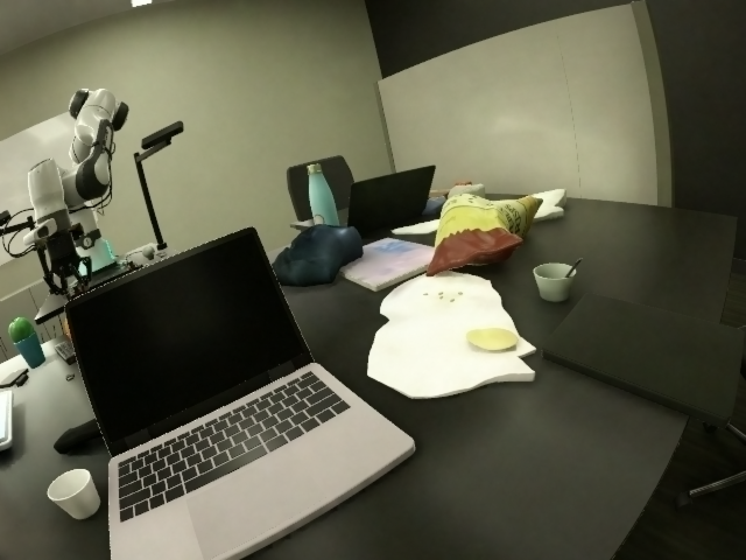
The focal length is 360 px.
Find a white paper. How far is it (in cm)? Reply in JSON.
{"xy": [414, 337], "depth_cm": 49.9}
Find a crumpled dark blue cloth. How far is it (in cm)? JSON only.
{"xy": [322, 257], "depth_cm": 78.3}
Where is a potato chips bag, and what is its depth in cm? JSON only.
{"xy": [476, 236], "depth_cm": 64.6}
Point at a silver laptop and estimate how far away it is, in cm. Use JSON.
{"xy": [238, 415], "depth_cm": 38.4}
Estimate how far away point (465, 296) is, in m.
0.576
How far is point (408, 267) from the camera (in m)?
0.738
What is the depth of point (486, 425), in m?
0.318
